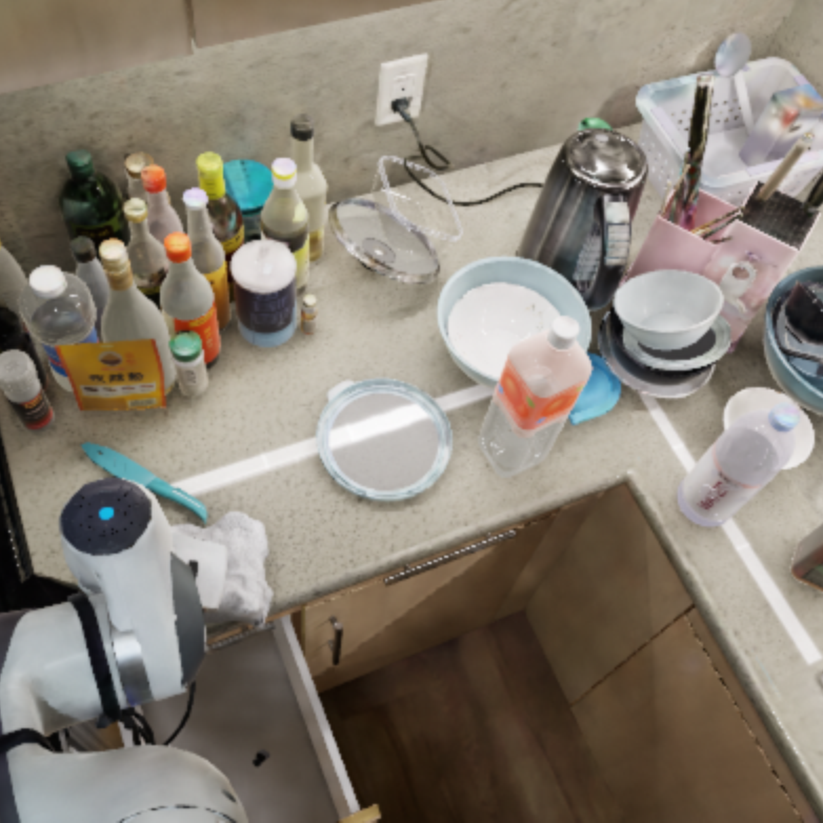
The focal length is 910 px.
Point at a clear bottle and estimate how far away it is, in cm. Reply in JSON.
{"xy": [539, 403], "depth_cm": 107.8}
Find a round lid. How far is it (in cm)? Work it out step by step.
Pixel: (375, 455)
Edges: (316, 439), (452, 439)
Span in the image = 452 - 316 = 136 px
Actual span: about 18.9 cm
Depth = focal length * actual span / span in the image = 910 * 18.9 / 136 = 126.5 cm
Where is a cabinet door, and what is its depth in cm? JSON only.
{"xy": [672, 699], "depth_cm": 142.6}
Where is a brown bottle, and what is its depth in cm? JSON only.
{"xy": [819, 567], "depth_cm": 118.1}
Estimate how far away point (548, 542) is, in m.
1.556
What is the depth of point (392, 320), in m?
1.376
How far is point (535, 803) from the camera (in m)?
1.867
